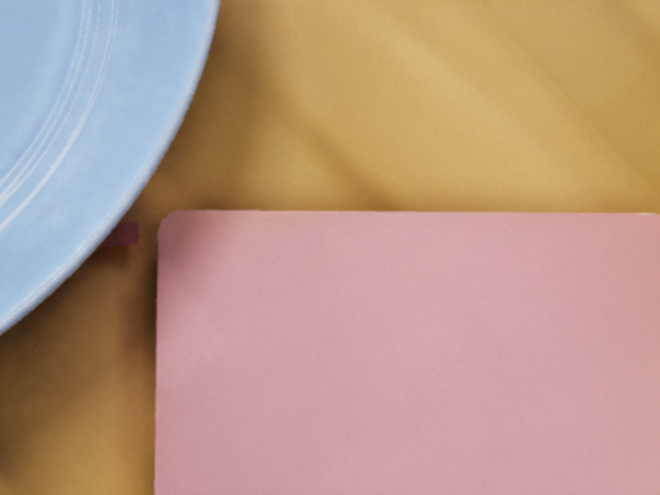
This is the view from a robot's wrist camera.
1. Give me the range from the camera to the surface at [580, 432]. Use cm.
21.4cm
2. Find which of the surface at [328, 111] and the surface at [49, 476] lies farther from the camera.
the surface at [328, 111]
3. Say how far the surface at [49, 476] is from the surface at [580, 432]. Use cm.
13.3cm
